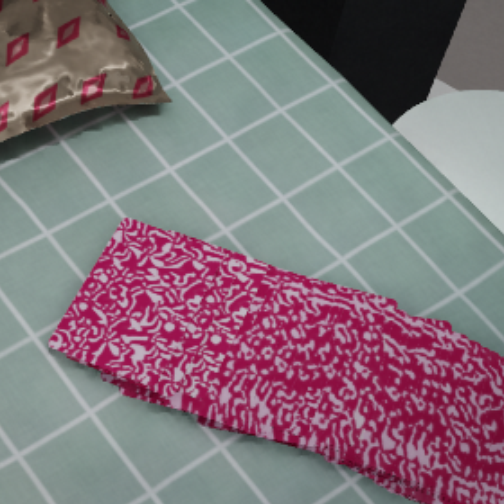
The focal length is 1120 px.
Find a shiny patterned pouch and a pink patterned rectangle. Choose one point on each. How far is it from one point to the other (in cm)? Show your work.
Shiny patterned pouch: at (67, 58), depth ~ 58.0 cm
Pink patterned rectangle: at (126, 288), depth ~ 54.1 cm
Offset across the image ~ 12.6 cm
Depth offset = 58.0 - 54.1 = 3.9 cm
Straight-line distance = sqrt(offset across the image**2 + depth offset**2) = sqrt(12.6**2 + 3.9**2) = 13.2 cm
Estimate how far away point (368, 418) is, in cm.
51.6
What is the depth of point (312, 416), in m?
0.514
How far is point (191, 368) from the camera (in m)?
0.522
